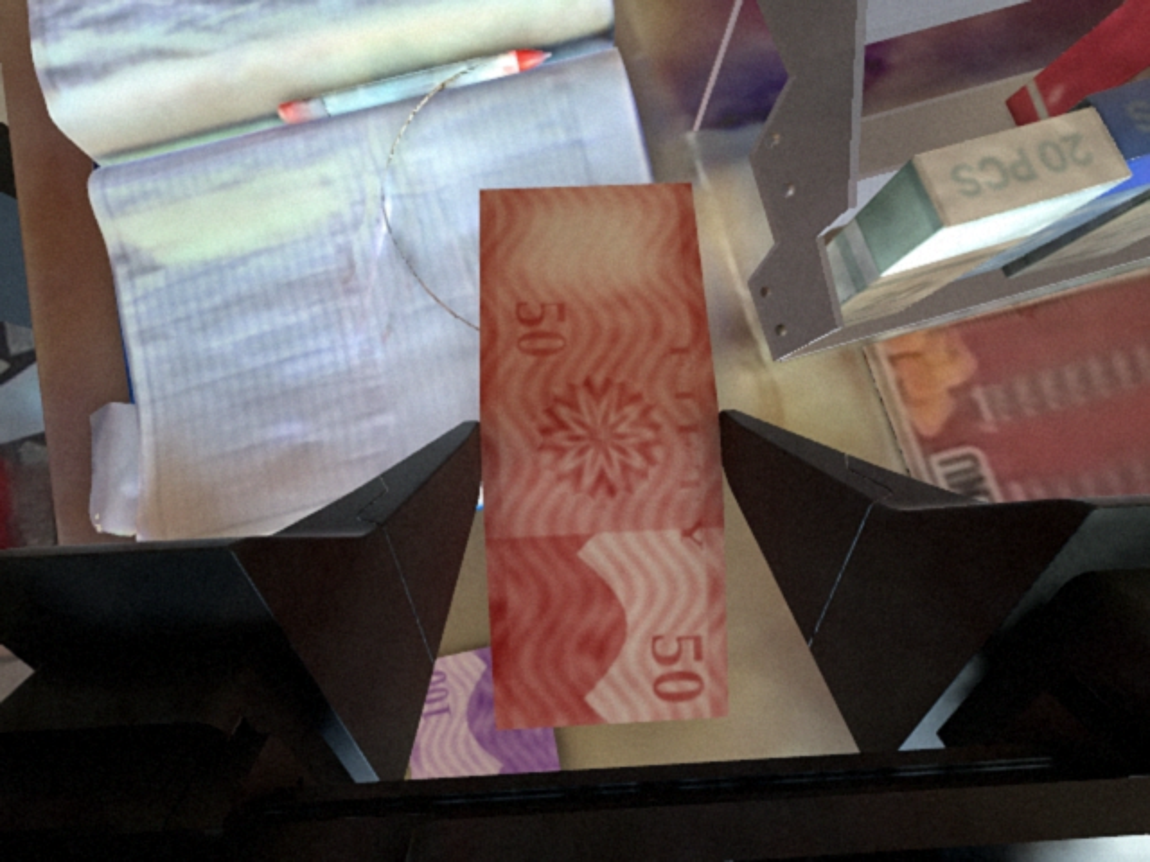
Q: Edge to edge, how wide is the red banknote at 579,471 in centimeters? Leave out the unit.
A: 6.4
Q: What's your best estimate of how long the red banknote at 579,471 is in centimeters? Leave out the unit.
A: 15.6
Q: Which would the camera see as farther away: the box at 884,243 or the white pen at 342,105?
A: white pen
